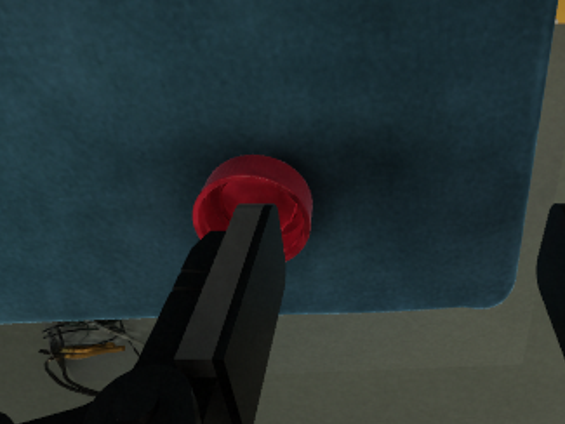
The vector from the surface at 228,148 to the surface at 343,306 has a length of 70 mm.
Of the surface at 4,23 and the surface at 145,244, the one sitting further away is the surface at 145,244.
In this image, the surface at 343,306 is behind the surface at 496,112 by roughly 51 mm.
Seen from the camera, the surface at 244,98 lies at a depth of 134 mm.
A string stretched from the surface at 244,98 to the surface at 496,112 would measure 67 mm.
